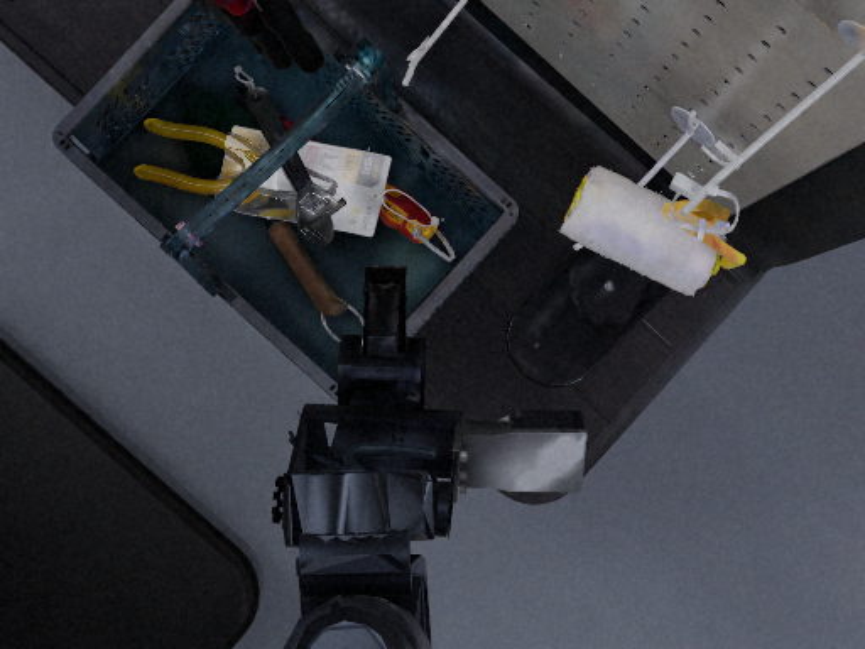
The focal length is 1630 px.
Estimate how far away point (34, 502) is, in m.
1.84
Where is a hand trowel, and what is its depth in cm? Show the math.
Position in the image: (318, 288)
Endpoints: (260, 217), (336, 314)
Apparent size = sqrt((336 - 260)^2 + (314 - 217)^2) = 123 px
Real size: about 10.4 cm
Distance = focal length * real size / apparent size = 1630 * 10.4 / 123 = 137.8 cm
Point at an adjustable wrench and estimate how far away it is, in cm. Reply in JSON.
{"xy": [306, 229], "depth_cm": 130.7}
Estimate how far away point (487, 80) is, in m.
1.38
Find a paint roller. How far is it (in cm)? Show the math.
Position in the image: (602, 215)
Endpoints: (579, 184), (745, 260)
Apparent size = sqrt((745 - 579)^2 + (260 - 184)^2) = 183 px
Real size: about 9.4 cm
Distance = focal length * real size / apparent size = 1630 * 9.4 / 183 = 83.7 cm
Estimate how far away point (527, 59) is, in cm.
136.7
